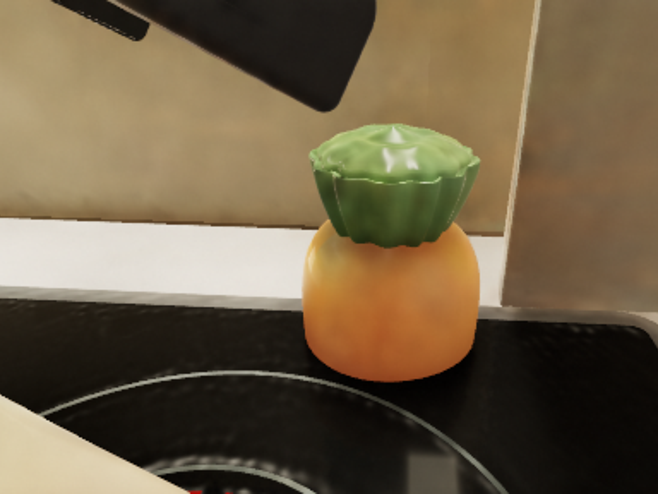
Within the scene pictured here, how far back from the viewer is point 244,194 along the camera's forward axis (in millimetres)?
185

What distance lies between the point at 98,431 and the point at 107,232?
0.09m

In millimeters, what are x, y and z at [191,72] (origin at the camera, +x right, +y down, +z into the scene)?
(-40, -50, 169)

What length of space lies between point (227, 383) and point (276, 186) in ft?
0.27

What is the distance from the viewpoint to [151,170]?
0.18 m

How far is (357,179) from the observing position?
98 millimetres

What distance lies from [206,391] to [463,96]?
0.11 meters

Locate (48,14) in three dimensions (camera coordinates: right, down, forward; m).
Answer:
(-0.078, -0.065, 0.166)

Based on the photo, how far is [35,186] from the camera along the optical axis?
193 mm

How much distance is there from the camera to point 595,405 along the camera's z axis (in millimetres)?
104

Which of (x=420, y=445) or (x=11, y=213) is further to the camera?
(x=11, y=213)

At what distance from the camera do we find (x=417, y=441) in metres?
0.10

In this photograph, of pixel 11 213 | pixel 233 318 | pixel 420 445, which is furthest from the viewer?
pixel 11 213

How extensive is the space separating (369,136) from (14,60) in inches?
4.91

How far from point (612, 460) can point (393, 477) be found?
0.04 metres

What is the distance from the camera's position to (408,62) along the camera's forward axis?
15.9cm

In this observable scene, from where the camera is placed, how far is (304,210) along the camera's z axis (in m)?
0.18

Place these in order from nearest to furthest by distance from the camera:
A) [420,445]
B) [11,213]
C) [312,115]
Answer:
[420,445] → [312,115] → [11,213]

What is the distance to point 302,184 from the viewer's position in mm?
180

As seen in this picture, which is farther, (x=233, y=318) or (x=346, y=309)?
(x=233, y=318)

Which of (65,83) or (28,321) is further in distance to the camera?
(65,83)

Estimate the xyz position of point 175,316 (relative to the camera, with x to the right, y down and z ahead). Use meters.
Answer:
(-0.035, 0.016, 0.136)

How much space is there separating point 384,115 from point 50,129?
0.338 feet
